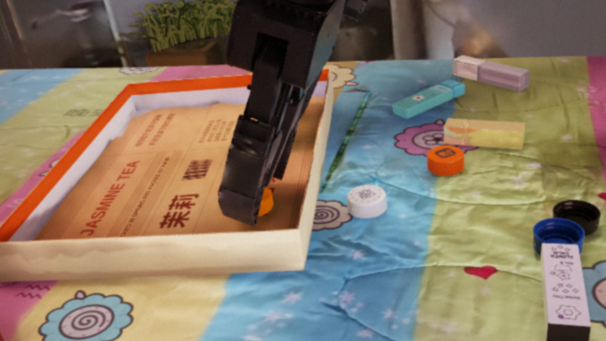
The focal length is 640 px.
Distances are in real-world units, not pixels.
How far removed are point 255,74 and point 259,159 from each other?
0.188ft

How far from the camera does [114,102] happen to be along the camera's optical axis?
68.4 cm

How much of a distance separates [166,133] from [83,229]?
0.170 meters

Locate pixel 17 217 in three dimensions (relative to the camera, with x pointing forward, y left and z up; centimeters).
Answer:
(50.1, 22.1, -3.6)

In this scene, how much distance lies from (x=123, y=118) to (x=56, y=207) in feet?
0.561

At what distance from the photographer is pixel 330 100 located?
656 millimetres

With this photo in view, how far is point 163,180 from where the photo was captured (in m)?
0.578

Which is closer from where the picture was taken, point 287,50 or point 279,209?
point 287,50

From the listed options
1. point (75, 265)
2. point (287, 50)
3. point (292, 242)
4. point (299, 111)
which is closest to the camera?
point (287, 50)

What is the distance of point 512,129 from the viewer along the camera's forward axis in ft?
1.794

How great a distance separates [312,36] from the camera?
0.383 m

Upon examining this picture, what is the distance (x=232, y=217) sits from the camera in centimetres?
47.0

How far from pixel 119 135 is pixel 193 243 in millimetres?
281

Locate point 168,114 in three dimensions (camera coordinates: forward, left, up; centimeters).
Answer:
(70.8, 14.7, 6.1)

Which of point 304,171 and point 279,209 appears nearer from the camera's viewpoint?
point 279,209

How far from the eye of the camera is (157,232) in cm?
50.3

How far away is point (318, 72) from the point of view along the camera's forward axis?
430mm

